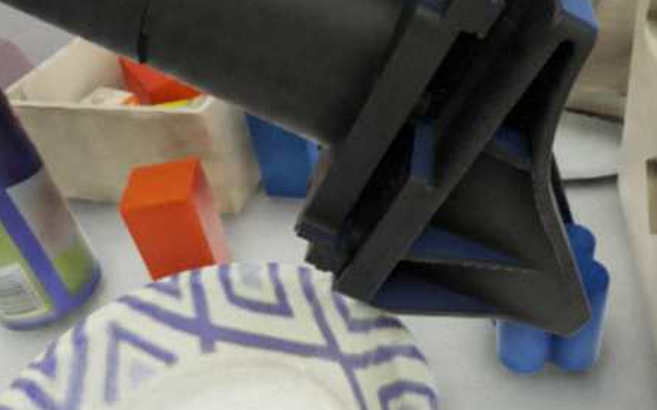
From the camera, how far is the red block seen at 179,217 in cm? around 26.8cm
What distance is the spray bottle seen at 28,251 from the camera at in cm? around 28.1cm
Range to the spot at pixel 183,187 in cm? around 26.8cm
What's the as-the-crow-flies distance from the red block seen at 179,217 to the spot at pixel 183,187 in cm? around 1.2cm
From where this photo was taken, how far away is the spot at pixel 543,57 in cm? around 13.4cm
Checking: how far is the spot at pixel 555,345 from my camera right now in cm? around 23.4cm
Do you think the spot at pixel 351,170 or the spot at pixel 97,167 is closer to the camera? the spot at pixel 351,170
